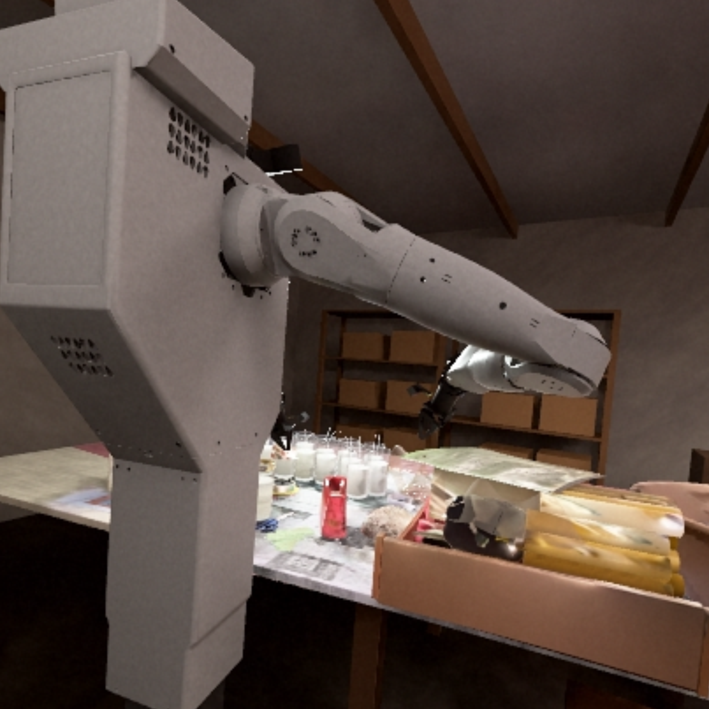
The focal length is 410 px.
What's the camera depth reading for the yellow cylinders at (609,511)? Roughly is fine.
~26 in.
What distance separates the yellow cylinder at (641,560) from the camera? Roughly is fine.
~24 in.
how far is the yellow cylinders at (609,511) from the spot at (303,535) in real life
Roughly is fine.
~27 in.
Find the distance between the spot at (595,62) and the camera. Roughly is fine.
~77 in.
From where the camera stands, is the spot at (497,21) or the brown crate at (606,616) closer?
The brown crate at (606,616).
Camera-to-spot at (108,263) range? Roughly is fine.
~18 in.
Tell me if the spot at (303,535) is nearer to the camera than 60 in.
Yep.
